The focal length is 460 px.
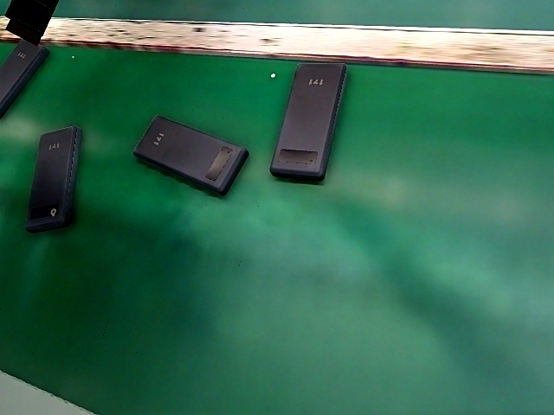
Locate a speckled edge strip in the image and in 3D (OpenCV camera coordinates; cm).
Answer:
(278,39), at (0.1, -16.6, 45.0)

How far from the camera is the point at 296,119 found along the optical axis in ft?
1.313

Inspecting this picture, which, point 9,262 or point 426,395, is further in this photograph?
point 9,262

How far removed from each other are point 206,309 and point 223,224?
0.242ft

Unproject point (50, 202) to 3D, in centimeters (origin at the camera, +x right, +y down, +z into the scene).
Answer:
(-22.5, -0.5, 45.3)

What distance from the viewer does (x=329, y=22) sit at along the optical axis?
1.445ft

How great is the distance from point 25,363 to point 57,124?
0.833ft

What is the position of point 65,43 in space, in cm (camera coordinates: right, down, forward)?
(-25.7, -19.9, 55.4)

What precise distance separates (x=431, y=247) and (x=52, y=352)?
0.336 m

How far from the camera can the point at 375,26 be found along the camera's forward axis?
0.421m

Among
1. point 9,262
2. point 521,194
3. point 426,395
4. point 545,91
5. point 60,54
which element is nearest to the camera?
point 426,395

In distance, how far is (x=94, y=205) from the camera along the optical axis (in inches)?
17.72

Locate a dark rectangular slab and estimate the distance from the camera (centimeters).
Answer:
(61, 152), 47.3 centimeters

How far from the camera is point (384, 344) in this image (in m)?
0.324

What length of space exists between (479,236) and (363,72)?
0.583 feet

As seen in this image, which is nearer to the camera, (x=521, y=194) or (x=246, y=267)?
(x=521, y=194)

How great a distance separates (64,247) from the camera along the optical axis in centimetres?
44.3

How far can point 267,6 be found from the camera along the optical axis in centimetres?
47.3

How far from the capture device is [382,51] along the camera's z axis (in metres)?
0.409
